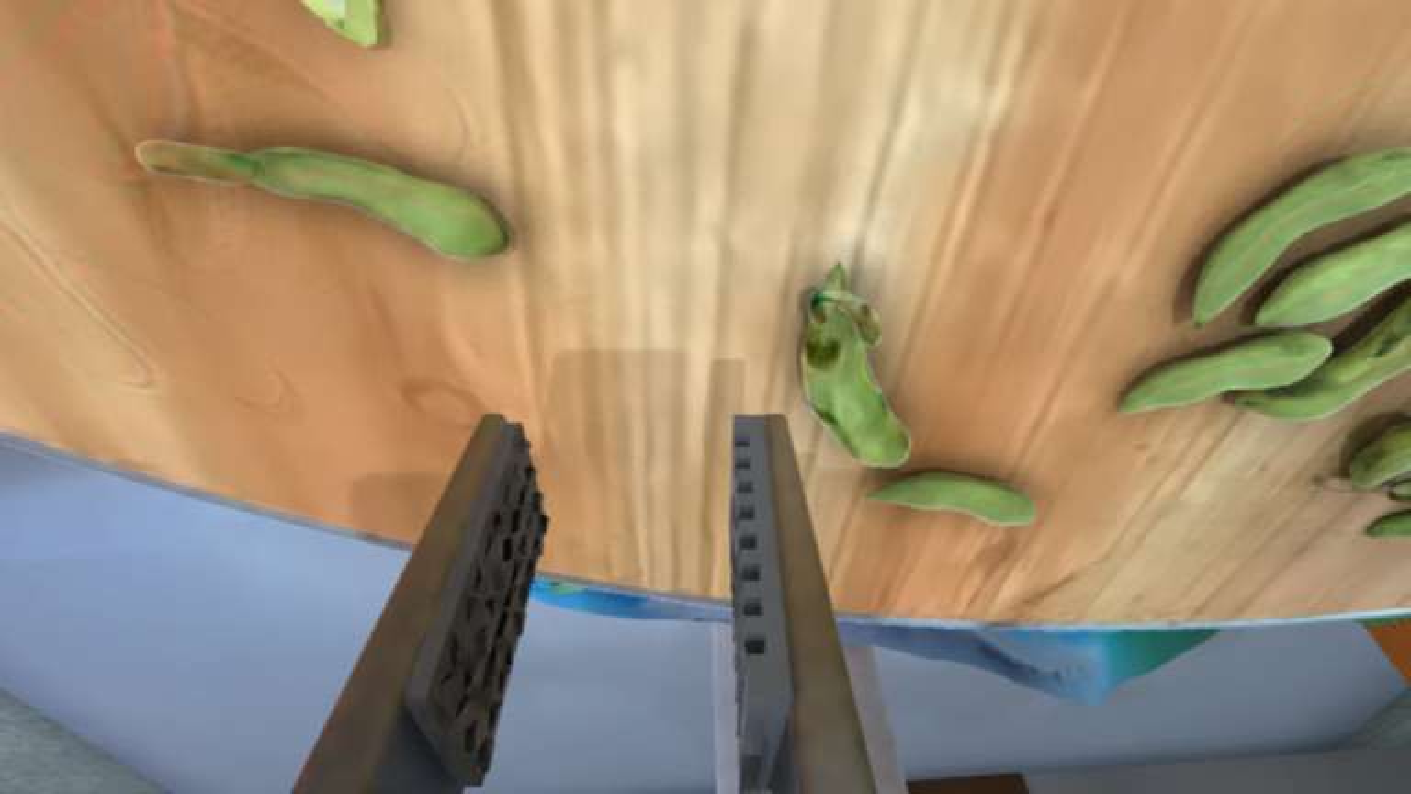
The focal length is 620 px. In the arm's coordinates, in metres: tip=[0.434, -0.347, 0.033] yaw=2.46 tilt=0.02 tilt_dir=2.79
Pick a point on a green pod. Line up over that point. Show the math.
Green pod: at (452, 230)
Spot straight below the gripper: (654, 303)
Error right in the image ≈ -0.034 m
Error up in the image ≈ 0.020 m
Image right, in the arm's axes = (cos(yaw), sin(yaw)) = (cos(2.46), sin(2.46)) = (-0.777, 0.630)
Image up, in the arm's axes = (-sin(yaw), cos(yaw)) = (-0.630, -0.777)
Move = error right * image right + error up * image up = -0.034 * (-0.777, 0.630) + 0.020 * (-0.630, -0.777) = (0.014, -0.037) m
New position = tip + move = (0.434, -0.347) + (0.014, -0.037) = (0.448, -0.384) m
Distance to move = sqrt(0.014^2 + (-0.037)^2) = 0.040 m
Lined up before the move (within 0.02 m)? 0.040 >= 0.02, so no
